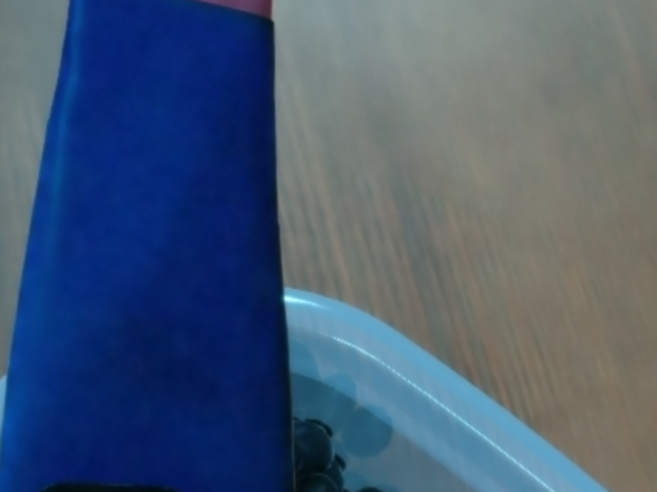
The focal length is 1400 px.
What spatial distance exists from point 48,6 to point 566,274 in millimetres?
124

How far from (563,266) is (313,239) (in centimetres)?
5.1

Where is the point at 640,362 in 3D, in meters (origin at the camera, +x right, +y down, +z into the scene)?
(0.062, 0.023, 0.282)

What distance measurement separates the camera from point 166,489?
112 mm

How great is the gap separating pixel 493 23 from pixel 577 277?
6.0cm

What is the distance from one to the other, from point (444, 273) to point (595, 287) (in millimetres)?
31

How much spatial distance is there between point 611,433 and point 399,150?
7.2 cm

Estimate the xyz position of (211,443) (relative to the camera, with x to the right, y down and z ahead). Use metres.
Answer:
(-0.010, 0.016, 0.115)

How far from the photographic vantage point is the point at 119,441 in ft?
0.38

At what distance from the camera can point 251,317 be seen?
0.383ft

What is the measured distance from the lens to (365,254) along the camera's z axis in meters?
0.29

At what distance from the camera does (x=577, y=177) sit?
29.5cm

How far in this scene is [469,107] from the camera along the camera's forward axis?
0.30 meters

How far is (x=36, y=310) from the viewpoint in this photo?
4.59 inches

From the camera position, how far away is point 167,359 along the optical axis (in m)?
0.12

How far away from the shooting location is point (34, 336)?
0.12m

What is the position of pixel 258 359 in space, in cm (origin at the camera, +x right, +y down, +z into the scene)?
(-0.6, 0.9, 11.6)
